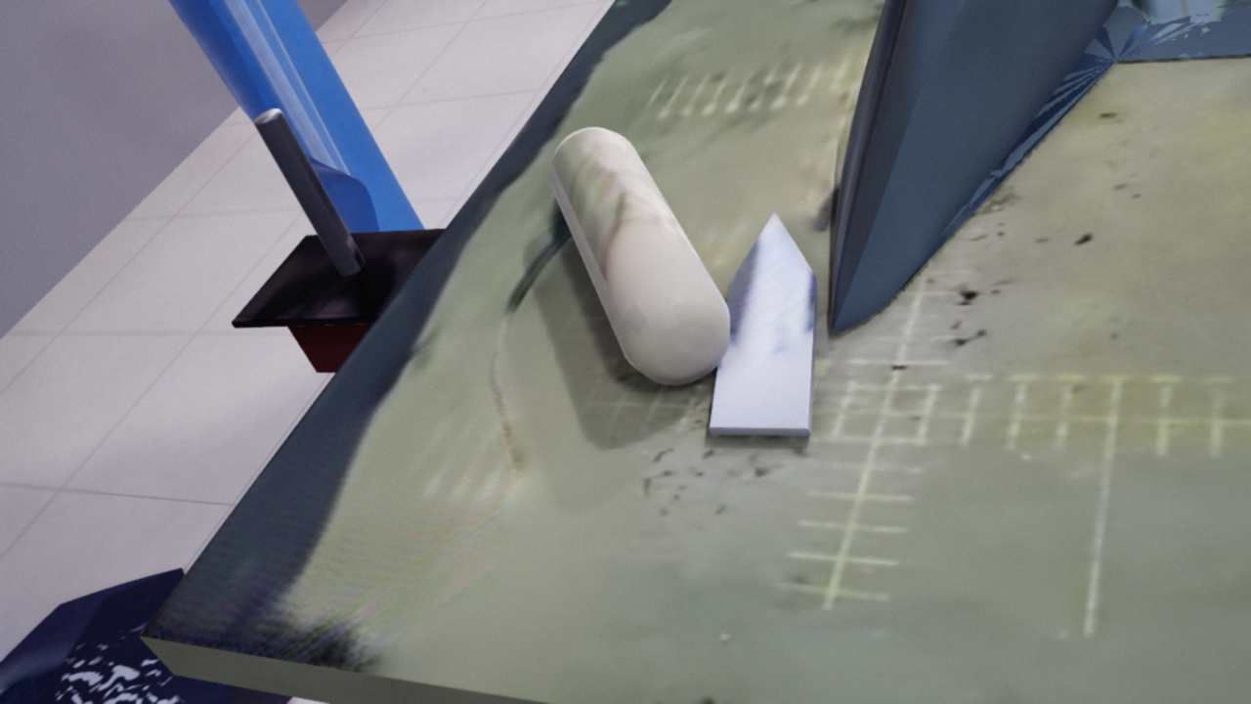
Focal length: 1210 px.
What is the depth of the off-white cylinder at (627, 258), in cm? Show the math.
Actual size ≈ 3.4 cm
Opposite edges: (590, 275), (685, 234)
Size in the image = sqrt((685 - 590)^2 + (275 - 234)^2) = 103 px
Depth = focal length * actual size / size in the image = 1210 * 3.4 / 103 = 39.9 cm
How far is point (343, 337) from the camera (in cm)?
53.7
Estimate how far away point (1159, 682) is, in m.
0.256
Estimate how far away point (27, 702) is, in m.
1.753
